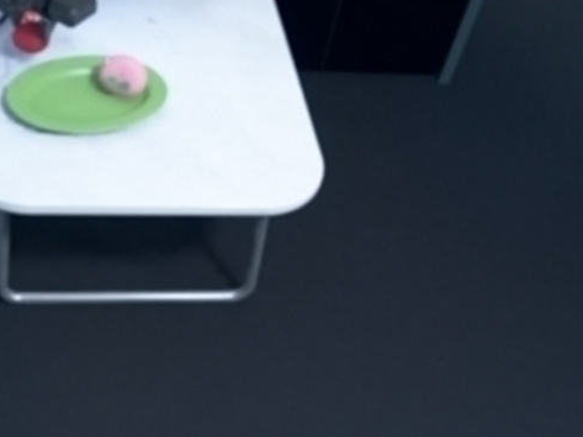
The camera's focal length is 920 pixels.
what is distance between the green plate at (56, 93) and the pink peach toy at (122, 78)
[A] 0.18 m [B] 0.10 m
B
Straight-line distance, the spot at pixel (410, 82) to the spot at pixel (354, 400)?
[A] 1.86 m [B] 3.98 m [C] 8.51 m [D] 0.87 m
D
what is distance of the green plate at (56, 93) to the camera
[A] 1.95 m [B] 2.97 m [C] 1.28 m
C
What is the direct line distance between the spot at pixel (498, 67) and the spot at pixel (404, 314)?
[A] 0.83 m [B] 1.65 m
A
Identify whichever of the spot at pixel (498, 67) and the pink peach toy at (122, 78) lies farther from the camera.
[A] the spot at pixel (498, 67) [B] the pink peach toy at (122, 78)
A
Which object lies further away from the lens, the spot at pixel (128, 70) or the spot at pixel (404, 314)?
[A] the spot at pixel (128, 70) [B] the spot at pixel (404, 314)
B
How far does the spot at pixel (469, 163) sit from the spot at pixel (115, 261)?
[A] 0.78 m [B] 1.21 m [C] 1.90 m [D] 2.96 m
A
